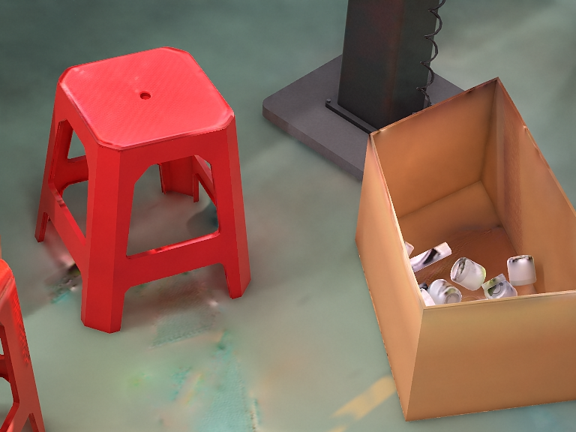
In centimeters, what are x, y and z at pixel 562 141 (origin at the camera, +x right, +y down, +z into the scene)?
(66.7, -18.1, 438.3)

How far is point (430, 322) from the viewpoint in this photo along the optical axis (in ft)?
11.414

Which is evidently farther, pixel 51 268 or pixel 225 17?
pixel 225 17

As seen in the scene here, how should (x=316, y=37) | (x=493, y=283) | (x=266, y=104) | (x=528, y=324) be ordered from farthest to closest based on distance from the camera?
1. (x=316, y=37)
2. (x=266, y=104)
3. (x=493, y=283)
4. (x=528, y=324)

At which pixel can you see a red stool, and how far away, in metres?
[158, 85], 3.710 metres

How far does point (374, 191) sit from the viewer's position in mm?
3826

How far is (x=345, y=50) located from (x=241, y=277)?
67.1 centimetres

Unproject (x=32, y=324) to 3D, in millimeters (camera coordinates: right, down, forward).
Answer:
(-538, 228, 3801)

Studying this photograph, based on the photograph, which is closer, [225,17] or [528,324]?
[528,324]

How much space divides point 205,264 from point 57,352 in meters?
0.359

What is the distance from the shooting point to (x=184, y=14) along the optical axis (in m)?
4.680

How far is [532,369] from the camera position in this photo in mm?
3639

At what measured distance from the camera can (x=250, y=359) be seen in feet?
12.351

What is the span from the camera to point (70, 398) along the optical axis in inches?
143.71

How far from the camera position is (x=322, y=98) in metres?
4.381

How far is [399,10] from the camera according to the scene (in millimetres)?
4053

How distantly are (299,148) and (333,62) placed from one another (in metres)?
0.309

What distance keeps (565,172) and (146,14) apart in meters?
1.169
